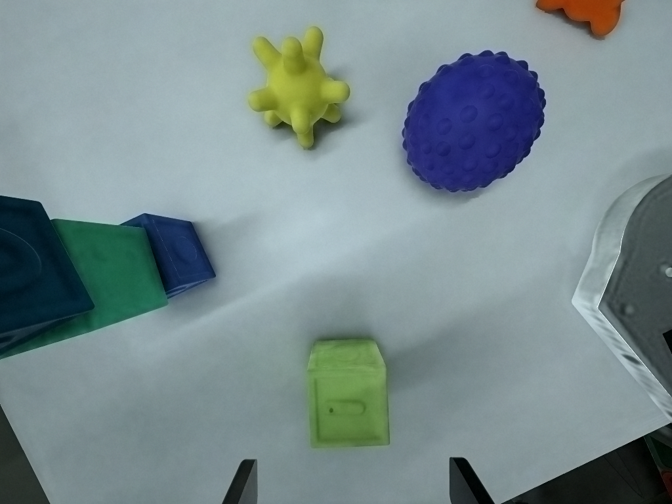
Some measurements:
Which of the purple ball at pixel column 463, row 109 or the blue block at pixel column 193, row 266 is the shorter distance from the camera?
The purple ball
Which of point column 530, row 2 or the light green cube at pixel column 352, row 410 is the shorter distance from the camera?
The light green cube at pixel column 352, row 410
Which of point column 96, row 266 or the yellow spiky toy at pixel column 287, row 100 is the shorter distance from the camera?
Point column 96, row 266
Which of point column 365, row 316 or point column 17, row 214 is the shorter distance from the camera?
Point column 17, row 214
